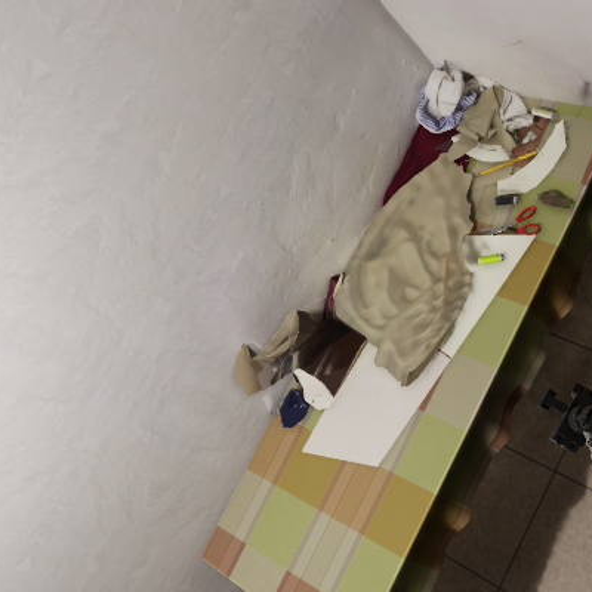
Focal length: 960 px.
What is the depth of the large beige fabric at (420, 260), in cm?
259.8
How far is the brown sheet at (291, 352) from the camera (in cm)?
264.4
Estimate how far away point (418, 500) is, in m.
2.383
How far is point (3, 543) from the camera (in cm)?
211.1
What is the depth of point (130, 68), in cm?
195.6
